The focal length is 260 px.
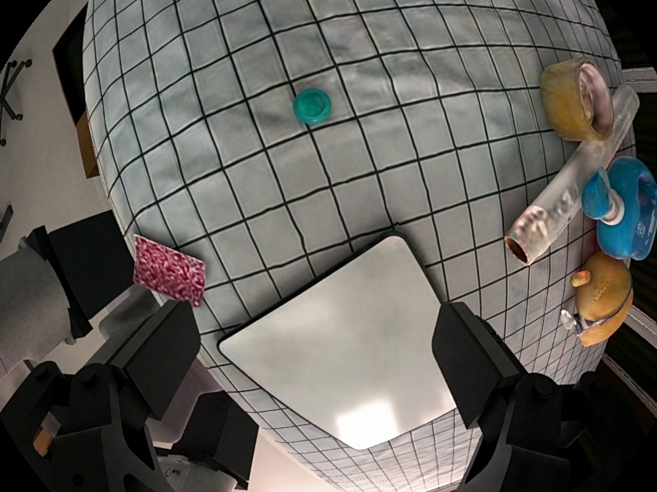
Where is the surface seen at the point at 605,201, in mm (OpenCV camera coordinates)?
(248, -40, 128)

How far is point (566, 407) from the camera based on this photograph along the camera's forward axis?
32mm

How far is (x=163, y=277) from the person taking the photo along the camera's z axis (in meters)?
0.220

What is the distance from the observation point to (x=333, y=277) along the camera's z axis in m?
0.217

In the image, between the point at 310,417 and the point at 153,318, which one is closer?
the point at 153,318

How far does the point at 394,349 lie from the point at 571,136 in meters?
0.299

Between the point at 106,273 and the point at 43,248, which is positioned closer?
the point at 43,248

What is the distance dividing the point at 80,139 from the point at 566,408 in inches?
33.68

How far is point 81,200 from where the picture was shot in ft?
2.608

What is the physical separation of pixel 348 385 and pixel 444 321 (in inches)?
9.13

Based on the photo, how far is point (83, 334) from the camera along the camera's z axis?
0.752ft

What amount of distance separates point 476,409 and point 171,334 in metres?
0.088

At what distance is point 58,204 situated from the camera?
789mm

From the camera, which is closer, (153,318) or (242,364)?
(153,318)

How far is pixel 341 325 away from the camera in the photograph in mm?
233

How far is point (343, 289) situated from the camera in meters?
0.221

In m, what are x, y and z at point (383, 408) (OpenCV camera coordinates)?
(0.072, 0.211, 0.280)

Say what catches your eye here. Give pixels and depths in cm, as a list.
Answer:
- yellow plush toy (611, 297): 17.0 cm
- yellow tape roll (561, 100): 14.1 cm
- whiteboard (361, 368): 25.3 cm
- playing card (181, 277): 22.1 cm
- teal round disc (314, 112): 17.1 cm
